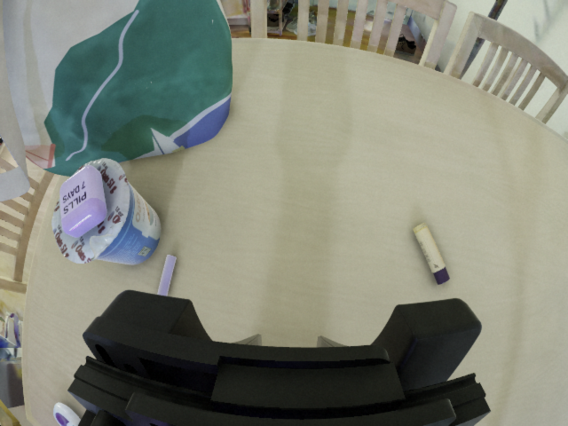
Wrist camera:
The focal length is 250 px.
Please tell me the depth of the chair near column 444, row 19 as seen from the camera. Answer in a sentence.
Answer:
I'd estimate 35.3 cm.
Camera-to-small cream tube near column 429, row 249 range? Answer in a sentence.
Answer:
Its depth is about 22.3 cm.
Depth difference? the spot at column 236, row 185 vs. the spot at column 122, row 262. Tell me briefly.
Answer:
Roughly 5.8 cm farther from the camera.
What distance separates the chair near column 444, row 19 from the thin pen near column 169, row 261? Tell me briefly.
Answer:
roughly 69.5 cm
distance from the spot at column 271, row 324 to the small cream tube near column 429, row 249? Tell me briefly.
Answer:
Just about 17.6 cm.
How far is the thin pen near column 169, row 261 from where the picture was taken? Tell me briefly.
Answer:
Roughly 22.5 cm from the viewpoint.
